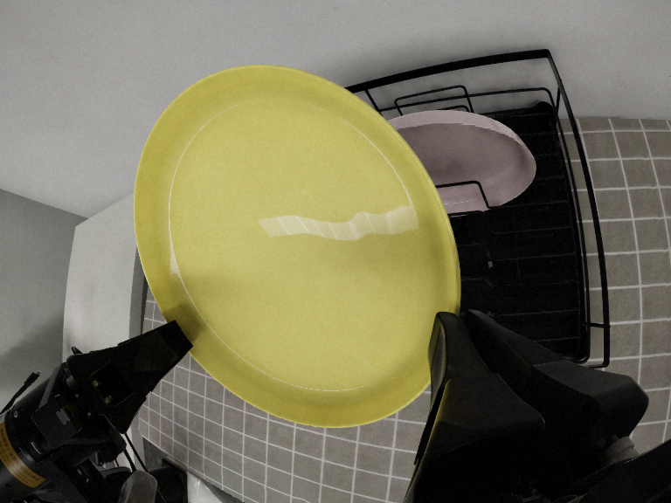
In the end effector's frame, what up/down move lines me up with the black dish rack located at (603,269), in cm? down: 1.4 centimetres
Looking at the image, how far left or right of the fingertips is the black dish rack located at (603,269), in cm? right: 15.6 centimetres
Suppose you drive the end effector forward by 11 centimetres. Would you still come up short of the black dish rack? nope
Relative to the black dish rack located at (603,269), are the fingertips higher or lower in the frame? lower
